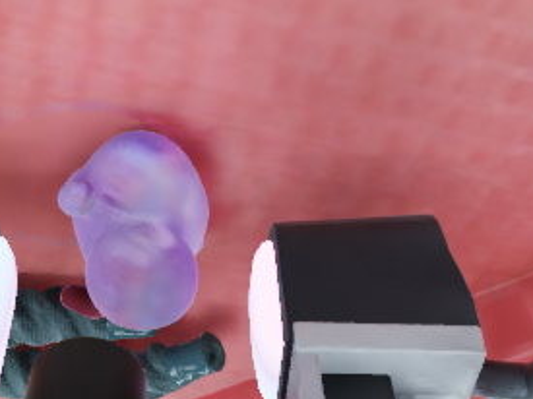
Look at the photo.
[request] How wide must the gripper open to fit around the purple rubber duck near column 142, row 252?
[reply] around 2.4 cm
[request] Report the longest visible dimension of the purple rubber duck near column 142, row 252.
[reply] around 3.5 cm
